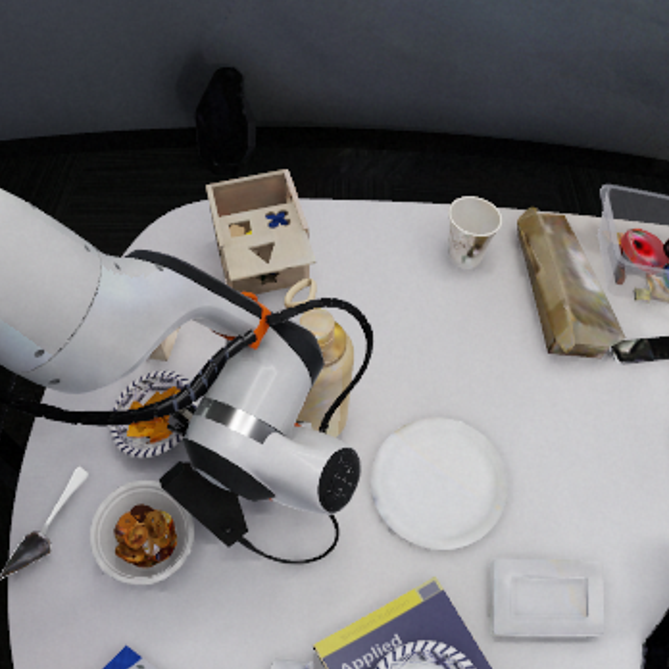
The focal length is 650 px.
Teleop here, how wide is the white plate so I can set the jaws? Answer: 201mm
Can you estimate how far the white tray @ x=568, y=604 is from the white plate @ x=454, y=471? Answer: 256mm
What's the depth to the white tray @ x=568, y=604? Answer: 809mm
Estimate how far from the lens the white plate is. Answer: 924mm
